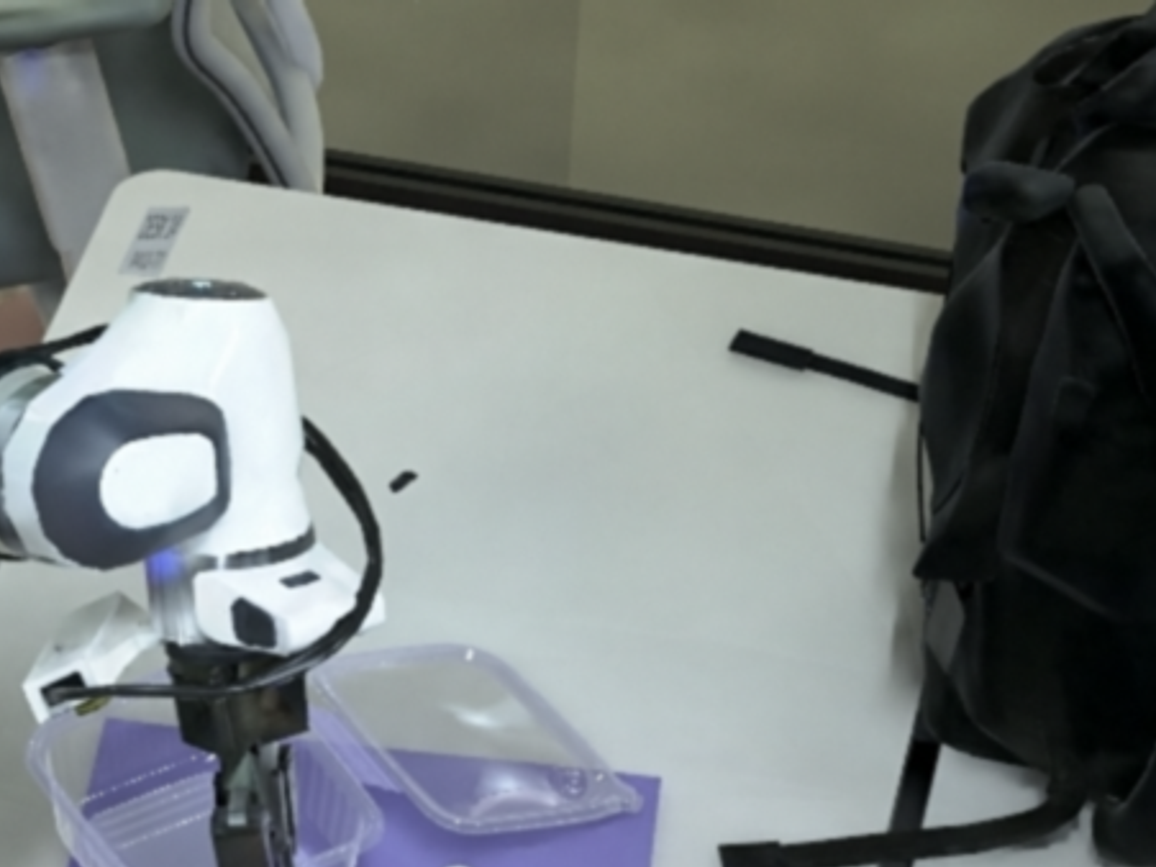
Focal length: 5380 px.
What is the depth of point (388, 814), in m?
3.08
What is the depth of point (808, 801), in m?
3.10
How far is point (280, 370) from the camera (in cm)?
268.4
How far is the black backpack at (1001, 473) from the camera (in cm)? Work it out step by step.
Real size ≈ 46.9 cm
Edges: (994, 848), (1010, 72)
Size in the image = sqrt((1010 - 994)^2 + (848 - 72)^2) = 776 px
Distance = focal length * real size / size in the image = 5380 * 46.9 / 776 = 325.2 cm
